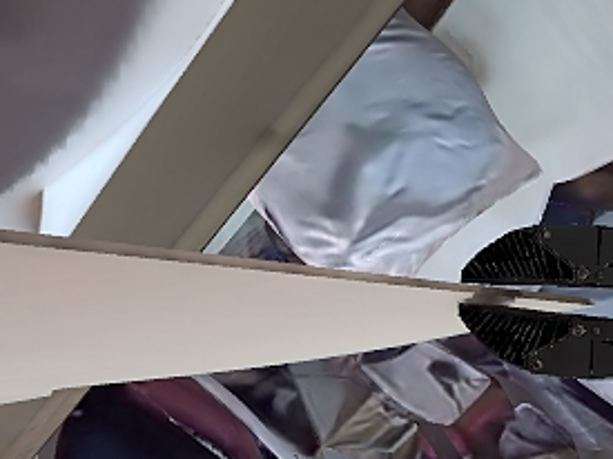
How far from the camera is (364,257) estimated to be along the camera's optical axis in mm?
1671

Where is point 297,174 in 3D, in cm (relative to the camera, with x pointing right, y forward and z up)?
(-2.3, 176.0, 11.1)

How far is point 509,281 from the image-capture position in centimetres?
40.2

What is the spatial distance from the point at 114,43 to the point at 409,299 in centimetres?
51.9

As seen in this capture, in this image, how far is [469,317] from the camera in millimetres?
420

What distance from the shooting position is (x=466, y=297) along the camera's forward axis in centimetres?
40.5

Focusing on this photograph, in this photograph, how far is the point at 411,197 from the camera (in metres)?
1.662

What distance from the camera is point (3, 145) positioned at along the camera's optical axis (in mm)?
839

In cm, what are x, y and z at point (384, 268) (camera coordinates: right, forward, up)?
(14.6, 169.6, -7.7)

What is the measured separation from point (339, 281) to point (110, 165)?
0.662m

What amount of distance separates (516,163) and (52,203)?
1132mm

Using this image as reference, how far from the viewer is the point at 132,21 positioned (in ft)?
2.618

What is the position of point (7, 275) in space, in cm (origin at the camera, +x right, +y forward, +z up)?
(-9.5, 25.8, -1.4)

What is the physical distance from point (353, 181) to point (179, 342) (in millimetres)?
1216

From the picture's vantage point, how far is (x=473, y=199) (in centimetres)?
172.5

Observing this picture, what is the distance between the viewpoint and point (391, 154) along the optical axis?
1.691 m
